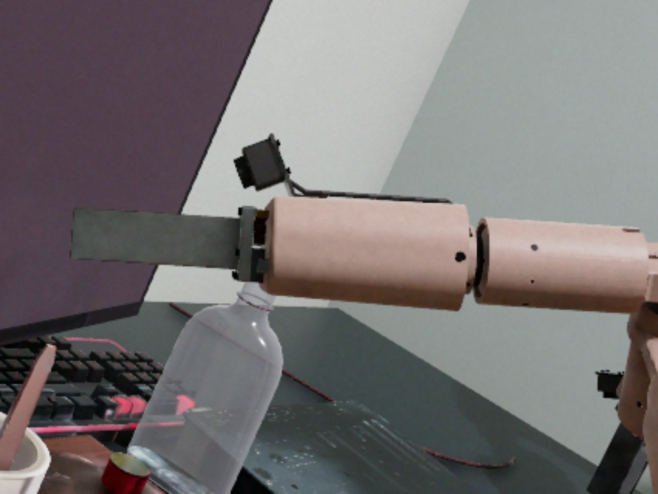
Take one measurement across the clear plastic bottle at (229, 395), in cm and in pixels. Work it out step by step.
Real span: about 8.3 cm
Endpoints: (165, 367), (266, 412)
Apparent span = sqrt((266 - 165)^2 + (412 - 367)^2) = 111 px
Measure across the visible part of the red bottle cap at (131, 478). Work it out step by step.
Real span: about 2.9 cm
Endpoints: (106, 466), (145, 485)
Apparent span = sqrt((145 - 106)^2 + (485 - 466)^2) = 43 px
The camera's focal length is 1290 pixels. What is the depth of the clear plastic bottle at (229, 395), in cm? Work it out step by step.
Depth = focal length * real span / apparent span = 1290 * 8.3 / 111 = 96.5 cm
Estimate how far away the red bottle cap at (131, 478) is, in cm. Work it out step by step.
Depth = focal length * real span / apparent span = 1290 * 2.9 / 43 = 87.0 cm
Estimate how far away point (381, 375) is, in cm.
152.1
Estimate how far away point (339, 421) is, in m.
1.166
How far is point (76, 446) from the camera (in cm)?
92.0
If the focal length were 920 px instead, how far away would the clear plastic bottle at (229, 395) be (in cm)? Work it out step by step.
Depth = focal length * real span / apparent span = 920 * 8.3 / 111 = 68.8 cm
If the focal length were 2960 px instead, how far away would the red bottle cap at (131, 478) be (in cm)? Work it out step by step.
Depth = focal length * real span / apparent span = 2960 * 2.9 / 43 = 199.6 cm
